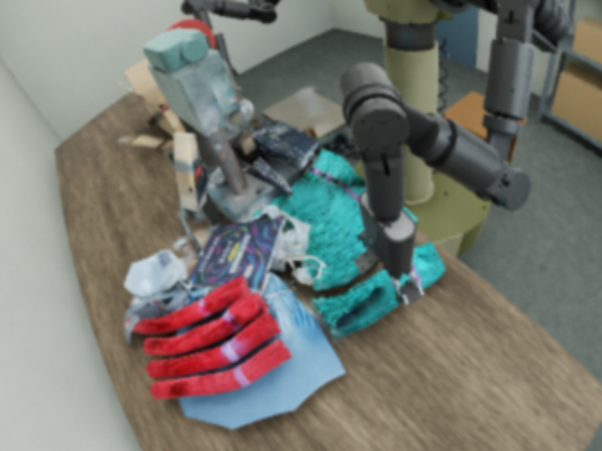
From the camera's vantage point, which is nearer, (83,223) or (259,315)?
(259,315)

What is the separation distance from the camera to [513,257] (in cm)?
134.9

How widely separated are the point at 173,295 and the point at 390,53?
818 millimetres

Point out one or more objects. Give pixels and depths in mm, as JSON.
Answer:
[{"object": "teal grey press machine", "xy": [196, 67], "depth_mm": 557}, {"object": "white plastic bag", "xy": [297, 239], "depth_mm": 712}]

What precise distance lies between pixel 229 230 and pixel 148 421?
482 millimetres

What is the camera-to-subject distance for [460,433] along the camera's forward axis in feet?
1.470

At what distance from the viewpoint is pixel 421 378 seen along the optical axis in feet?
1.733

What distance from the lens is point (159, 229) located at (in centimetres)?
90.5

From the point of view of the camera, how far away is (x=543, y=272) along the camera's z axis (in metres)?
1.265

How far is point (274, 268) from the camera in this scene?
2.396 ft

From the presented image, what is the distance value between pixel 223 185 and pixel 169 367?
1.570ft

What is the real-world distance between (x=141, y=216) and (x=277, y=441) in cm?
76.9

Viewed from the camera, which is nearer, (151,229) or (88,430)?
(88,430)

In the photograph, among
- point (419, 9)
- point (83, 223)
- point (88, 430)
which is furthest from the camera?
point (83, 223)

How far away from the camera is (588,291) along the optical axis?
1.141 m

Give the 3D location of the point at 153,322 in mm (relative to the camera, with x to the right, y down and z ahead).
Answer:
(-311, 201, 634)

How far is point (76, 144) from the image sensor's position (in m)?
1.491

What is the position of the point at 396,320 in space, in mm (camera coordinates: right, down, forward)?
(185, 181, 607)
